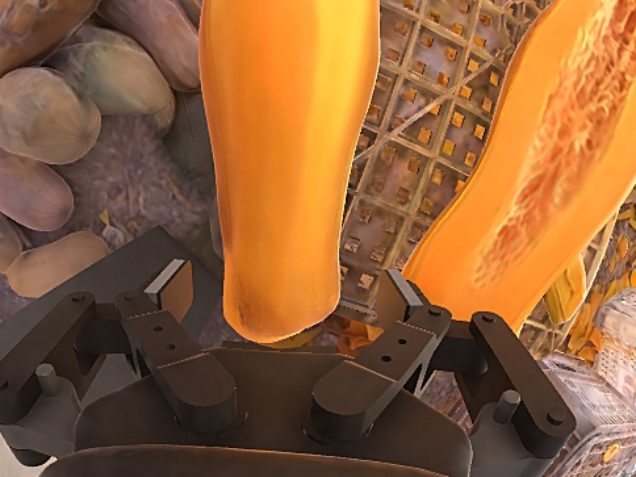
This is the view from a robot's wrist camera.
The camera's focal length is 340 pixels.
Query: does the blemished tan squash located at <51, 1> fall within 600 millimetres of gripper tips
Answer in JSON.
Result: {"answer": true}
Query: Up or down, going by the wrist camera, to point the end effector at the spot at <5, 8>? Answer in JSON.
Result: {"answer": "up"}
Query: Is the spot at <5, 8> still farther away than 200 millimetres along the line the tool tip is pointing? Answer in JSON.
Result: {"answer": false}
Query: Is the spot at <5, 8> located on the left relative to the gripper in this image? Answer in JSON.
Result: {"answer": true}
